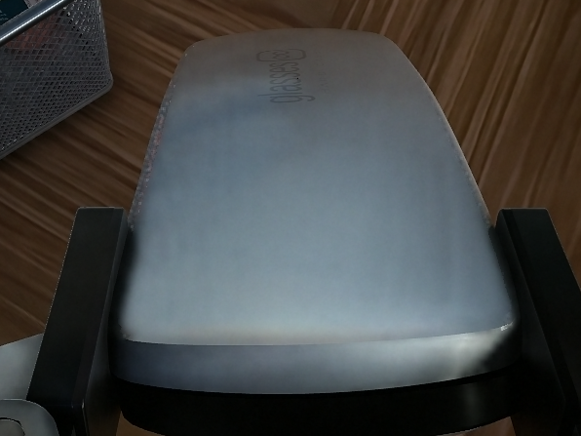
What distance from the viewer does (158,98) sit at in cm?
37.4

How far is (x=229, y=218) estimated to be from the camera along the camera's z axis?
12.7 cm

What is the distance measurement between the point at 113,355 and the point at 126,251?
0.018 m

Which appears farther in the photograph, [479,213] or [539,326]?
[479,213]

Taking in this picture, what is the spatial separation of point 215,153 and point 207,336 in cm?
4.6

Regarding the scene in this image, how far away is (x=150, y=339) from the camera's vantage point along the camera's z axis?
10.8 cm

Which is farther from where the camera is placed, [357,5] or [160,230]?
[357,5]

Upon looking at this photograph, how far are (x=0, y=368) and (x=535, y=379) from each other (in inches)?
2.61

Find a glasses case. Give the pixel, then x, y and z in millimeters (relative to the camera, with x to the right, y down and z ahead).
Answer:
(314, 209), at (3, -1, 128)

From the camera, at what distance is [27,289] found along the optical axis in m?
0.353

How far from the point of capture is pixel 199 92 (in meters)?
0.174

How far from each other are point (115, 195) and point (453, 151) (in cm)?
23.6

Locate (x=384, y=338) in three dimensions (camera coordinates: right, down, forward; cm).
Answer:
(1.1, 1.5, 10.7)

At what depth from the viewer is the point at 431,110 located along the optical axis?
0.164m

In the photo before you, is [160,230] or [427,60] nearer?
[160,230]

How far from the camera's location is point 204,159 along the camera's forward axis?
14.4cm

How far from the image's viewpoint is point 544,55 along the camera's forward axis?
1.236 feet

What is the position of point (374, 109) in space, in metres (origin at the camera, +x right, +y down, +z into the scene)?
(0.015, -0.020, 0.160)
